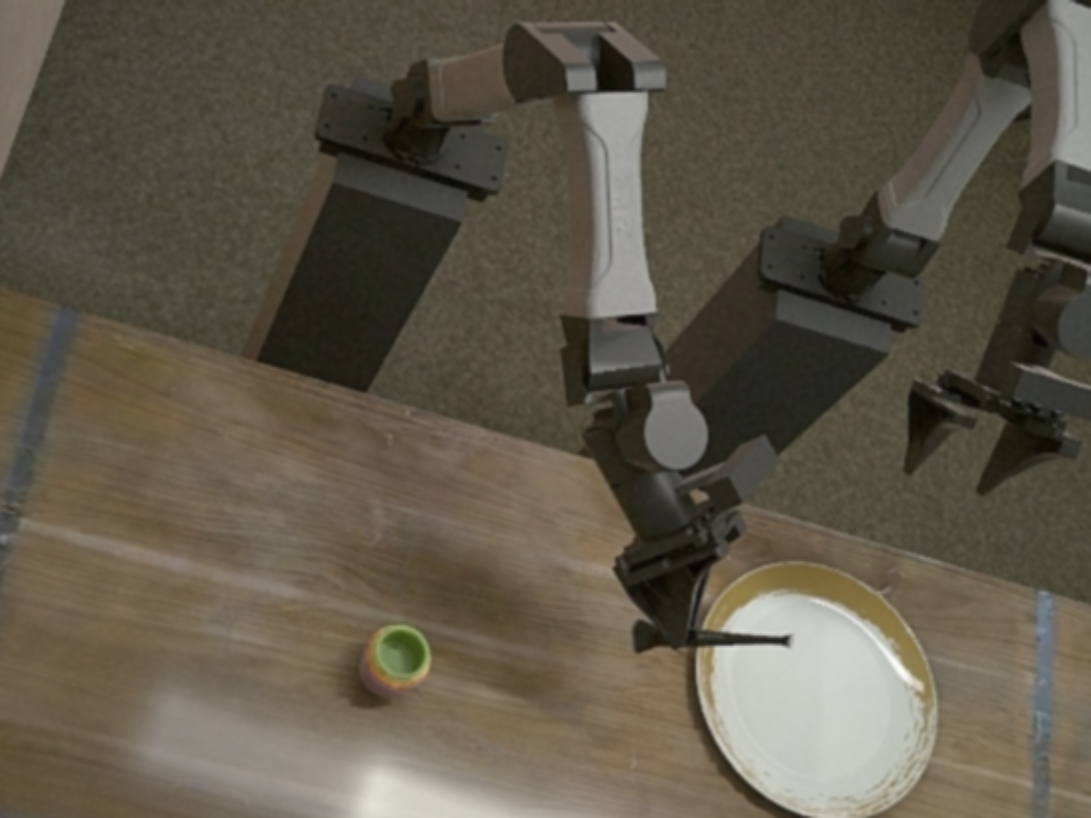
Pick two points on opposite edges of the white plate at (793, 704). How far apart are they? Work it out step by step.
Real size ≈ 26.3 cm
Edges: (755, 569), (877, 813)
Size in pixels = √((877 − 755)² + (813 − 569)²) = 273 px
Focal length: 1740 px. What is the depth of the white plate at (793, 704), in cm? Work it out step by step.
Distance from the camera = focal length × real size / size in pixels = 1740 × 26.3 / 273 = 167.6 cm
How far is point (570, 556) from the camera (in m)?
1.683
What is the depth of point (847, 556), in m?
1.794
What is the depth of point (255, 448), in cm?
161.6
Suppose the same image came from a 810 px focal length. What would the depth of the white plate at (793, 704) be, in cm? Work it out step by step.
Distance from the camera = focal length × real size / size in pixels = 810 × 26.3 / 273 = 78.0 cm
